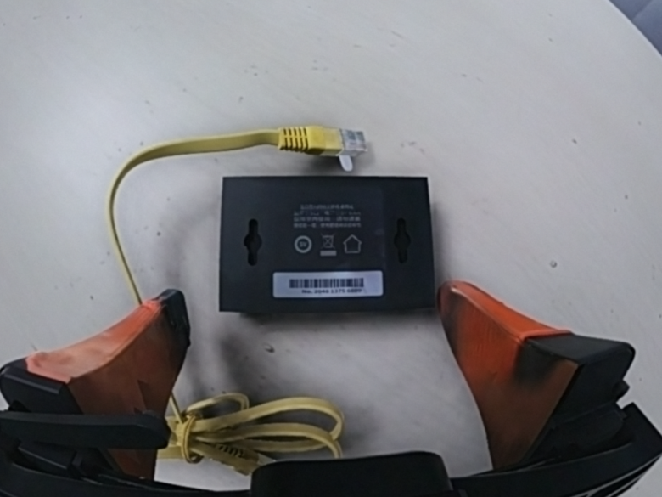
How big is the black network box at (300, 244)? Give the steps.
Actual size ≈ 8.2 cm
Endpoints: (219, 244), (432, 244)
Size in the image = 432 − 219 = 213 px
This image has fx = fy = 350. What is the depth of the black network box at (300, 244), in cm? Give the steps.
Depth = focal length × actual size ÷ size in the image = 350 × 8.2 ÷ 213 = 13.5 cm
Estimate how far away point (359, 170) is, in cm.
15.9
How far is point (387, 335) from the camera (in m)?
0.143
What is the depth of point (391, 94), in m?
0.168
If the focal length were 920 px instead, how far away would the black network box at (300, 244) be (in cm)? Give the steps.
Depth = focal length × actual size ÷ size in the image = 920 × 8.2 ÷ 213 = 35.4 cm
